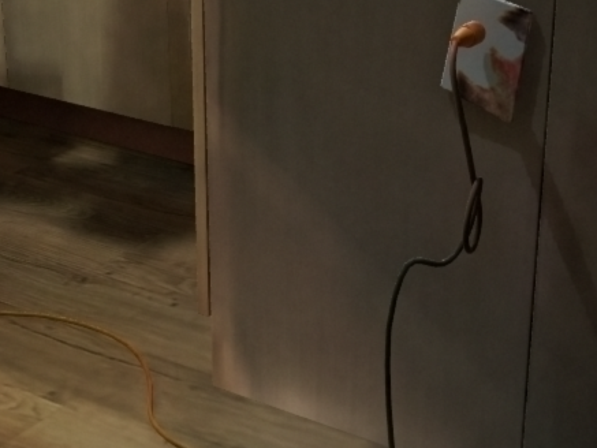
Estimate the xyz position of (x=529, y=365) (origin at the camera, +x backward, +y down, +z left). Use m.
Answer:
(-1.705, 0.162, -0.264)

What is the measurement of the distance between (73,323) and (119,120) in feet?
2.454

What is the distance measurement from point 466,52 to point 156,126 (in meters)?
1.249

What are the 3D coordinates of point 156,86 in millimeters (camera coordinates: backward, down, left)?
(-2637, -246, 254)

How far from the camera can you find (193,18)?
1.801 metres

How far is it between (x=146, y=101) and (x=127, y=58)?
0.281ft

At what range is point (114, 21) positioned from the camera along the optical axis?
263.9 centimetres

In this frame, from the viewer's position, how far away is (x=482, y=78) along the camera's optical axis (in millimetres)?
1599

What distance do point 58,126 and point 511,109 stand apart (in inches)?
58.84

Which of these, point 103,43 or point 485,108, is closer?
point 485,108

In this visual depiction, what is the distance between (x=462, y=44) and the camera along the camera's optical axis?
5.062 ft

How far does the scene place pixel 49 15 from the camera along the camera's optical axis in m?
2.723

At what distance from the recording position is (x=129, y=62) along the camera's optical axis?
8.705ft

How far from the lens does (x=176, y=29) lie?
8.413 feet

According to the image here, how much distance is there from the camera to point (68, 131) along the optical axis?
289.8 centimetres

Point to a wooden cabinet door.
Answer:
(202,127)

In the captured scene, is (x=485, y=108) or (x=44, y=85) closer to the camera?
(x=485, y=108)
